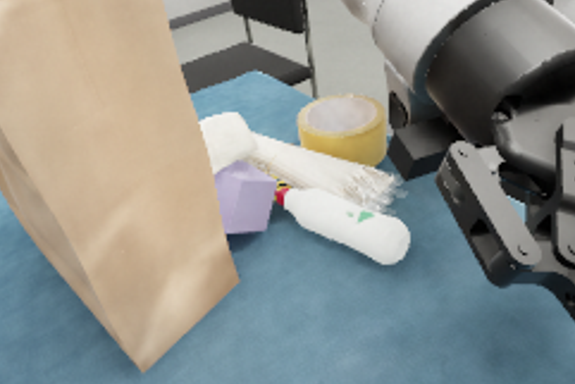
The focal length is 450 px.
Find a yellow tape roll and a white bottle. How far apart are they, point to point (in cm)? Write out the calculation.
Yellow tape roll: pixel (339, 125), depth ≈ 55.0 cm
White bottle: pixel (361, 234), depth ≈ 36.3 cm
Difference across the image ≈ 9.7 cm
Depth difference = 55.0 - 36.3 = 18.7 cm
Distance = sqrt(difference across the image^2 + depth difference^2) = sqrt(9.7^2 + 18.7^2) = 21.1 cm
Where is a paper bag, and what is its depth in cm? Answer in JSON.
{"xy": [48, 115], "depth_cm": 23.2}
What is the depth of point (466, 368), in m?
0.29
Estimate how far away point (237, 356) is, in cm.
32.4
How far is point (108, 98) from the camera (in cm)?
26.1
